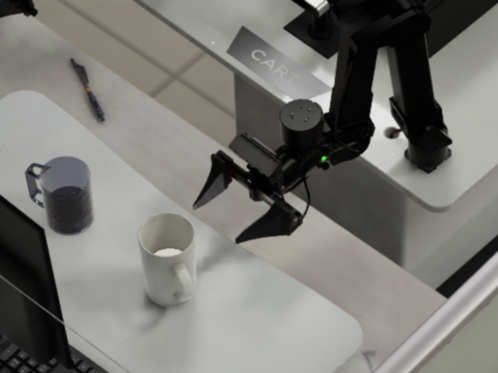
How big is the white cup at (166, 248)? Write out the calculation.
Actual span ~ 14.5 cm
Edge pixels: (166, 211), (166, 307)
Span in pixels = 307 - 211 = 96 px
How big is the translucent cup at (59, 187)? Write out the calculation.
Actual span ~ 11.8 cm
Edge pixels: (54, 158), (69, 235)
Span in pixels = sqrt((69 - 54)**2 + (235 - 158)**2) = 78 px
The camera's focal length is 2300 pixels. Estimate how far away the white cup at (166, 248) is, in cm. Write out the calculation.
Distance from the camera = focal length * actual span / span in pixels = 2300 * 14.5 / 96 = 347.4 cm
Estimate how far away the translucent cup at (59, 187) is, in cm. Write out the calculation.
Distance from the camera = focal length * actual span / span in pixels = 2300 * 11.8 / 78 = 347.9 cm
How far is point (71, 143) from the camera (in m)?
3.543
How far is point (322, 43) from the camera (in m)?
3.718
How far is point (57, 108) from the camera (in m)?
3.587
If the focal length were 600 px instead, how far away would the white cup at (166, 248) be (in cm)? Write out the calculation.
Distance from the camera = focal length * actual span / span in pixels = 600 * 14.5 / 96 = 90.6 cm
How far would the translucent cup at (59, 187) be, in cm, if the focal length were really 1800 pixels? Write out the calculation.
Distance from the camera = focal length * actual span / span in pixels = 1800 * 11.8 / 78 = 272.3 cm
